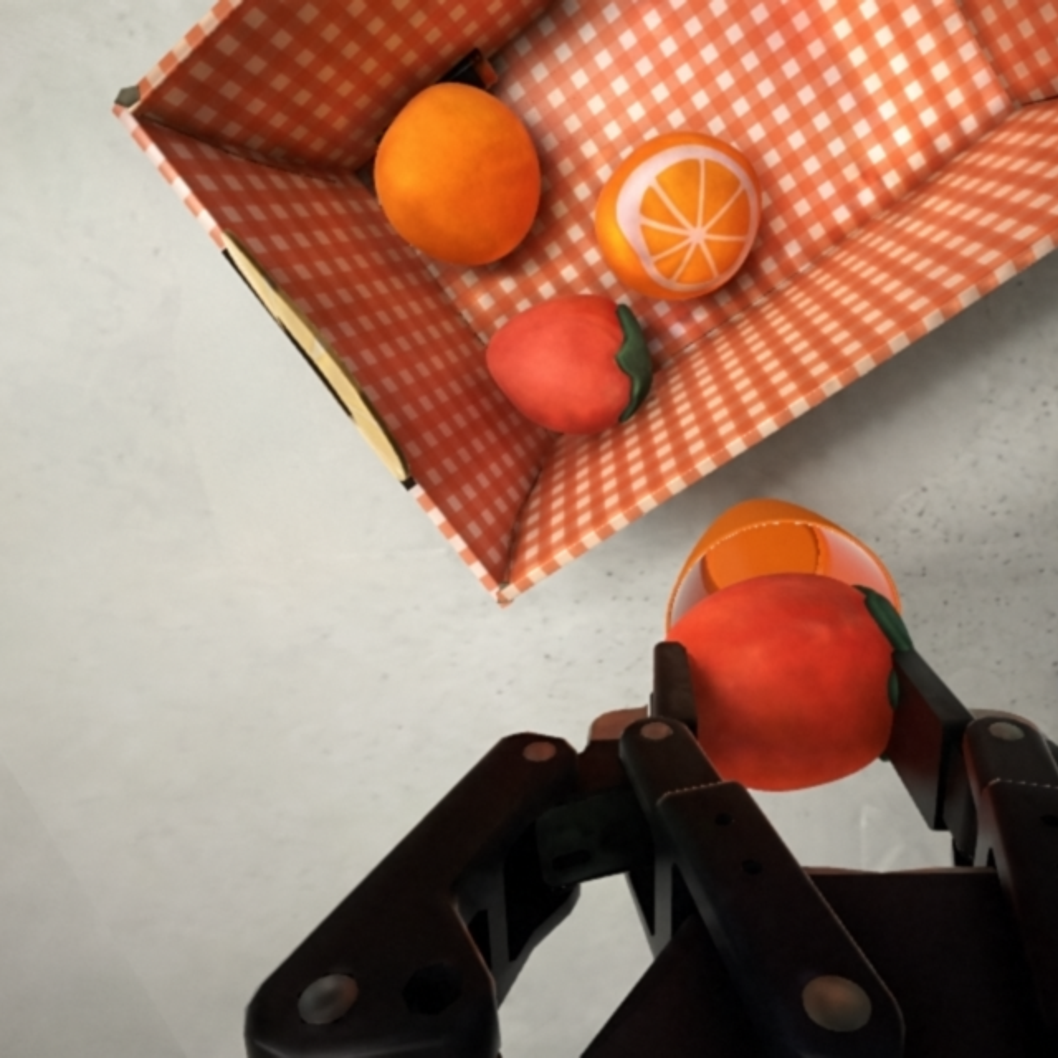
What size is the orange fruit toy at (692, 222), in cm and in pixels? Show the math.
True size ≈ 5.4 cm
Endpoints: (607, 180), (748, 250)
Size in pixels = √((748 - 607)² + (250 - 180)²) = 157 px
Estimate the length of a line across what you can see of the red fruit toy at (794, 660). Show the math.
True size ≈ 4.5 cm
Endpoints: (767, 575), (834, 781)
Size in pixels = √((834 - 767)² + (781 - 575)²) = 217 px
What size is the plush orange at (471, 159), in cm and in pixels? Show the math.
True size ≈ 5.6 cm
Endpoints: (414, 246), (507, 106)
Size in pixels = √((507 - 414)² + (246 - 106)²) = 168 px
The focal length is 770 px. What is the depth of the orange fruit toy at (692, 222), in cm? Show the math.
Distance = focal length × true size / size in pixels = 770 × 5.4 / 157 = 26.5 cm
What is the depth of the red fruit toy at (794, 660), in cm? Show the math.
Distance = focal length × true size / size in pixels = 770 × 4.5 / 217 = 16.0 cm
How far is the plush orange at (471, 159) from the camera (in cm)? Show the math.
Distance = focal length × true size / size in pixels = 770 × 5.6 / 168 = 25.7 cm
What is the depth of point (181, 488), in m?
0.348
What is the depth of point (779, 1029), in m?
0.067
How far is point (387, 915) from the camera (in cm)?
8.4
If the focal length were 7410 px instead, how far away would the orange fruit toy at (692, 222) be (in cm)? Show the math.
Distance = focal length × true size / size in pixels = 7410 × 5.4 / 157 = 254.9 cm
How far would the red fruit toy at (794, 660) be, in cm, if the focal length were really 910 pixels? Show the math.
Distance = focal length × true size / size in pixels = 910 × 4.5 / 217 = 18.9 cm
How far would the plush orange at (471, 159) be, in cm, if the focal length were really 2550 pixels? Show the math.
Distance = focal length × true size / size in pixels = 2550 × 5.6 / 168 = 85.0 cm
